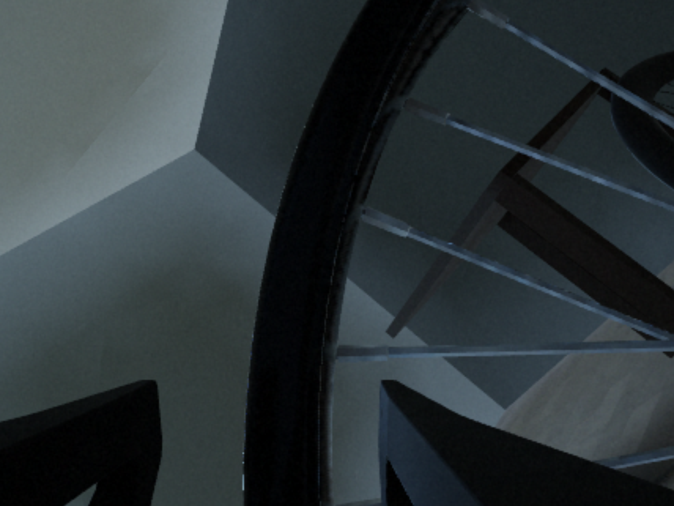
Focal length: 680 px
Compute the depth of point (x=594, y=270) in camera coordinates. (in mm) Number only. 1454
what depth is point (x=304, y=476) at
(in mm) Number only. 126
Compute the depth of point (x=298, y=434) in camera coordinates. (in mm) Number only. 127
